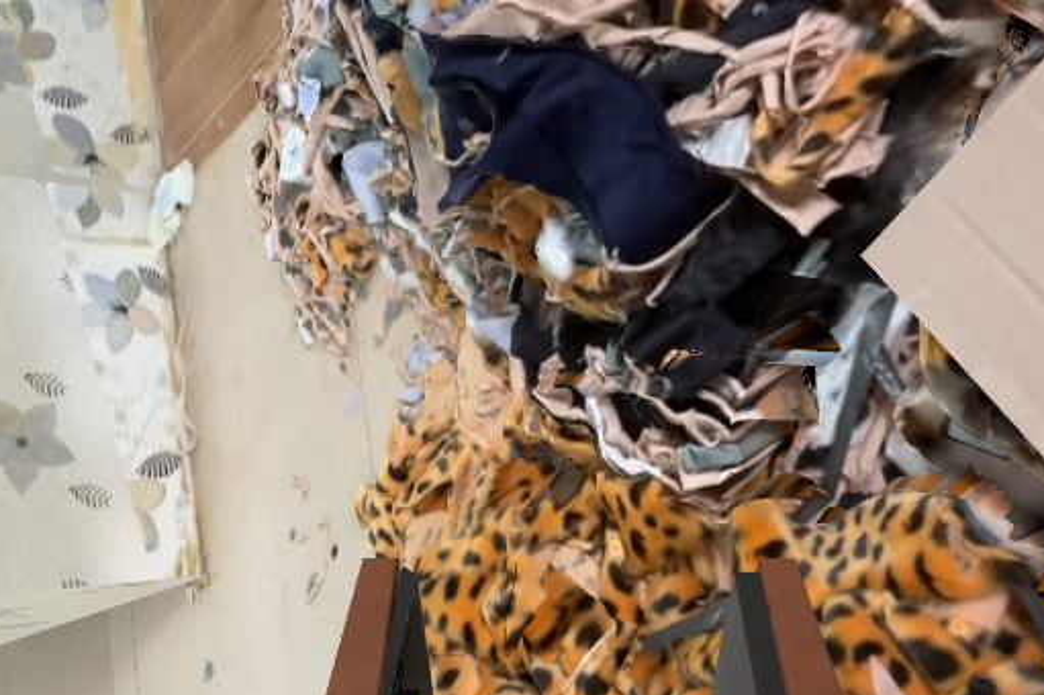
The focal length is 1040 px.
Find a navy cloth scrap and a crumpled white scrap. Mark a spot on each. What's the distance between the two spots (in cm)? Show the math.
Navy cloth scrap: pixel (640, 197), depth ≈ 49.9 cm
Crumpled white scrap: pixel (176, 176), depth ≈ 116.9 cm
Gap in the image plane ≈ 48.2 cm
Depth gap = 116.9 - 49.9 = 67.0 cm
Distance = √(gap in the image plane² + depth gap²) = √(48.2² + 67.0²) = 82.5 cm
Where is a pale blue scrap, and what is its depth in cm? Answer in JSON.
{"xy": [368, 184], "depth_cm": 79.5}
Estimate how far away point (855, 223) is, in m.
0.469
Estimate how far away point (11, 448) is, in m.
1.036
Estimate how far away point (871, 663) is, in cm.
42.4
